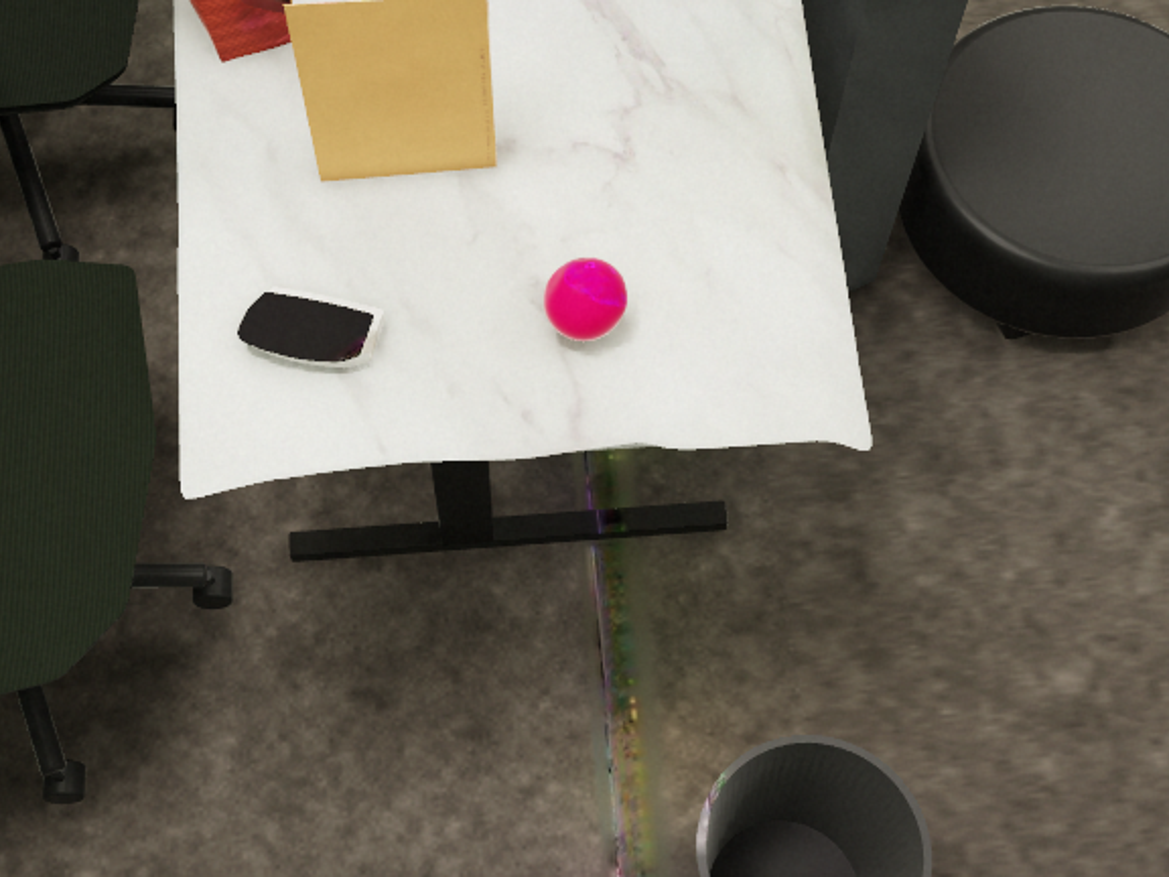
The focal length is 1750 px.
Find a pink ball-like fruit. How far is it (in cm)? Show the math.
Position in the image: (587, 297)
Edges: (543, 299), (627, 299)
Size in pixels = 627 - 543 = 84 px
True size ≈ 7.5 cm
Distance from the camera = focal length × true size / size in pixels = 1750 × 7.5 / 84 = 156.2 cm
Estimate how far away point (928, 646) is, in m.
2.223
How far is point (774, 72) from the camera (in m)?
1.748
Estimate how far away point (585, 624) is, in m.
2.239
